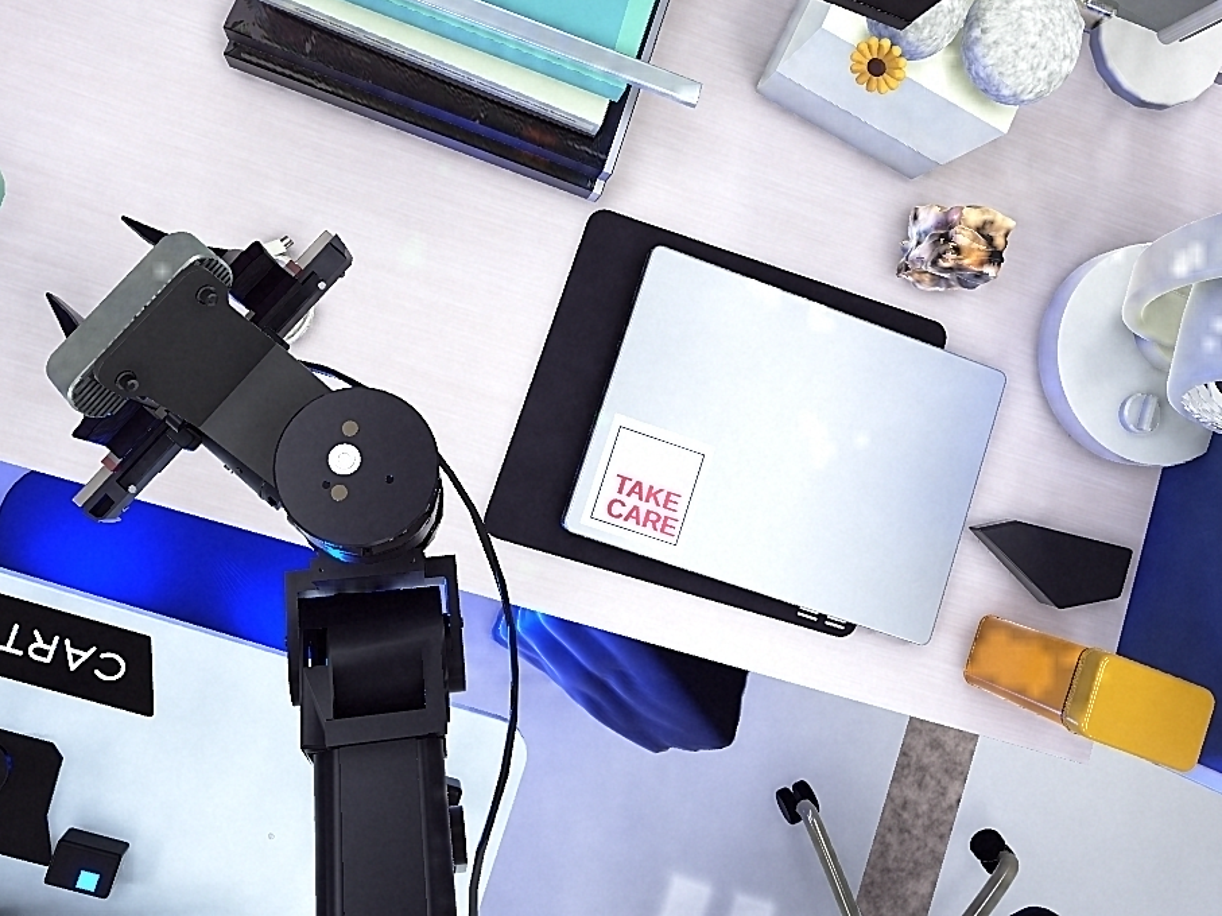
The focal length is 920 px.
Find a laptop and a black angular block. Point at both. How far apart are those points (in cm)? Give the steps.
Laptop: at (873, 445), depth ≈ 72.1 cm
Black angular block: at (1090, 579), depth ≈ 74.3 cm
Offset across the image ≈ 21.4 cm
Depth offset = 74.3 - 72.1 = 2.2 cm
Total distance = √(offset across the image² + depth offset²) = √(21.4² + 2.2²) = 21.5 cm
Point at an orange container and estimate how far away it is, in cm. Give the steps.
Location: (1017, 659)
Edges: (1011, 703), (1036, 630)
Size in pixels = √((1036 - 1011)² + (703 - 630)²) = 77 px
Real size ≈ 5.7 cm
Depth = focal length × real size / size in pixels = 920 × 5.7 / 77 = 68.1 cm
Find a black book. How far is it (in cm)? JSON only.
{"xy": [477, 108], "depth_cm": 65.9}
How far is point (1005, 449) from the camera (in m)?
0.758
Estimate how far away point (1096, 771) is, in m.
1.576
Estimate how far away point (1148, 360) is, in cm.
74.1
